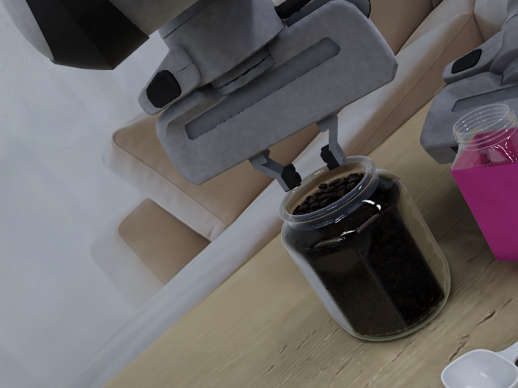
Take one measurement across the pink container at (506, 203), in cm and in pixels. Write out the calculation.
True size ≈ 13.8 cm
Edge pixels: (506, 104), (506, 261)
Size in the image = 261 − 104 = 157 px
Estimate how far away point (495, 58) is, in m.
0.473
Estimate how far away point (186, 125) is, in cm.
42.6
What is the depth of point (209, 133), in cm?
42.2
